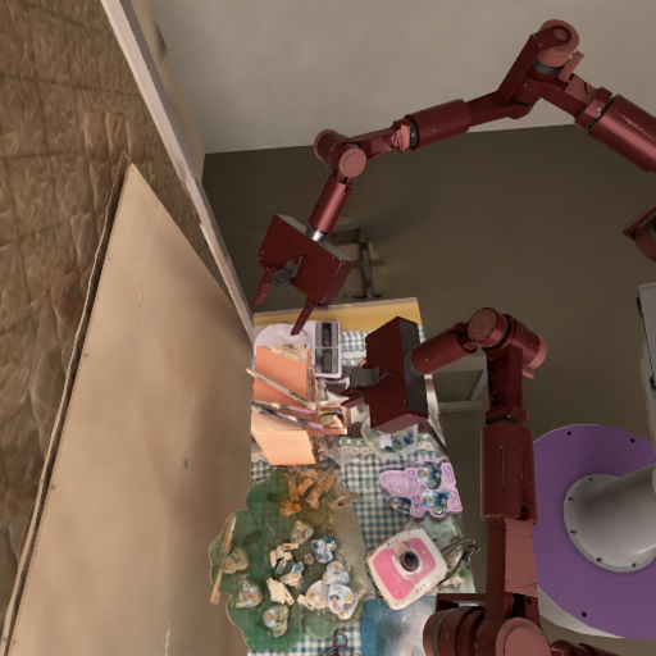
Tell me the distance from the viewpoint to the peach drawer organiser seen at (291, 458).
1063mm.
Tell me the distance from the viewpoint to the green scalloped slab seen at (251, 533).
1042mm.
Tell me the distance from the viewpoint to the flower ornament seen at (244, 600).
978mm.
Tell me the distance from the viewpoint to the surface at (31, 538).
763mm.
Tell me the distance from the viewpoint to the surface at (418, 141).
856mm.
Tell me the distance from the viewpoint to the surface at (313, 587).
972mm.
The peach drawer organiser seen at (291, 458) from the flower ornament seen at (244, 600), distance?
283mm.
